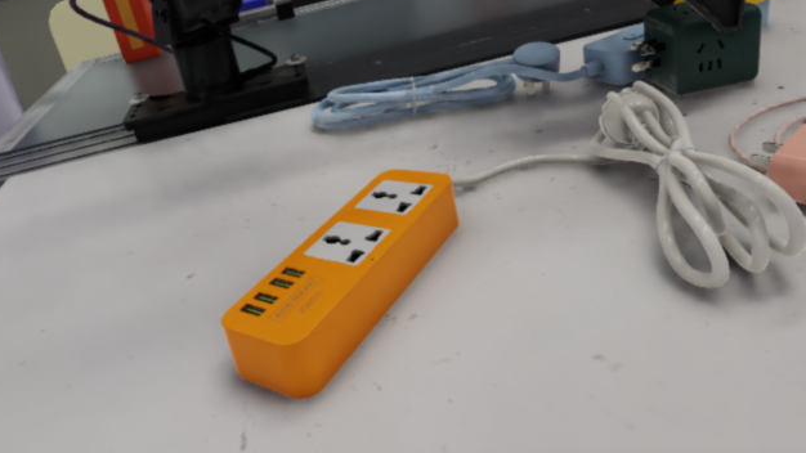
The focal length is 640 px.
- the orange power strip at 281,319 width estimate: 6 centimeters.
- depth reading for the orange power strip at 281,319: 29 centimeters.
